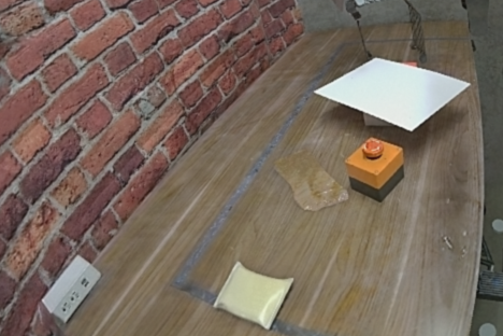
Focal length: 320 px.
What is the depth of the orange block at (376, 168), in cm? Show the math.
Actual span ≈ 9.2 cm
Edges: (357, 149), (395, 187)
Apparent span = √((395 − 357)² + (187 − 149)²) = 54 px
Distance from the camera = focal length × actual span ÷ apparent span = 320 × 9.2 ÷ 54 = 54.5 cm
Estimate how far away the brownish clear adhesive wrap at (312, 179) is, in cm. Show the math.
Actual span ≈ 7.8 cm
Edges: (292, 192), (325, 171)
Apparent span = √((325 − 292)² + (192 − 171)²) = 39 px
Distance from the camera = focal length × actual span ÷ apparent span = 320 × 7.8 ÷ 39 = 64.0 cm
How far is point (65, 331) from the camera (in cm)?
51.5
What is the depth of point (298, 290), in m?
0.447
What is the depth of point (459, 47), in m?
0.842
